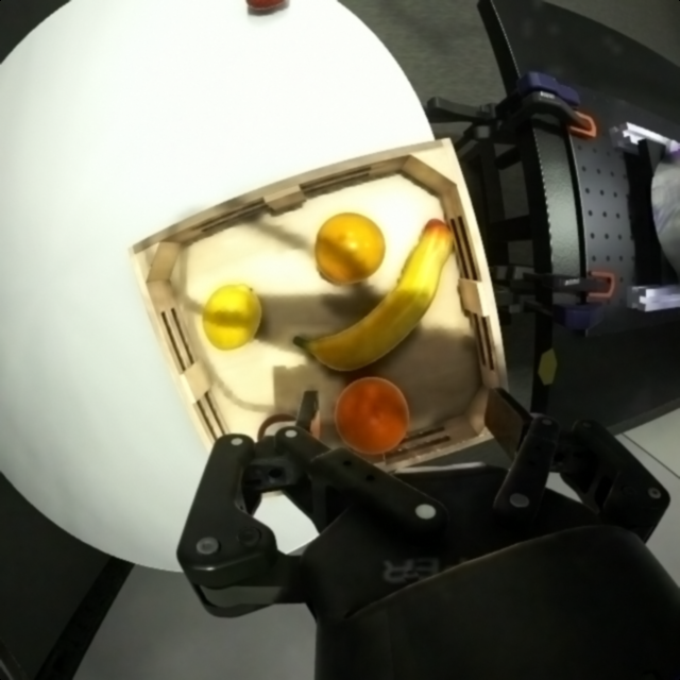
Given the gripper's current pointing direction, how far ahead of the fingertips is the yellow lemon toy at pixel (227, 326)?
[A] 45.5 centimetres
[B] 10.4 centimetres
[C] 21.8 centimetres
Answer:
B
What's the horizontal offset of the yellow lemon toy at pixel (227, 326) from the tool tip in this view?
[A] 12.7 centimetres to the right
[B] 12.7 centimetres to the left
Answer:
B
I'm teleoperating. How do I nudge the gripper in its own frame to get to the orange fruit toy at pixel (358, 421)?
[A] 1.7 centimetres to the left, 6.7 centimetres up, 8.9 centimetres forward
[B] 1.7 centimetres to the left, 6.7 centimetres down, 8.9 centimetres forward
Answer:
B
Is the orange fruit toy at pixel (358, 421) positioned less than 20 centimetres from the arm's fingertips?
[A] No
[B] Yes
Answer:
B
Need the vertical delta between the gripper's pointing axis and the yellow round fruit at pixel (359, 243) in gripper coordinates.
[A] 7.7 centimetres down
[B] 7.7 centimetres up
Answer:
B
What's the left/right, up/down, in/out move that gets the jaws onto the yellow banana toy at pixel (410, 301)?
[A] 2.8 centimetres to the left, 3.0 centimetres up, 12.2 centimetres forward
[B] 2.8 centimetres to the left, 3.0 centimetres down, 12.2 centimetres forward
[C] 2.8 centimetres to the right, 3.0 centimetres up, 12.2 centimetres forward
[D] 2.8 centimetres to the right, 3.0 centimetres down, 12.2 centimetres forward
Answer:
C
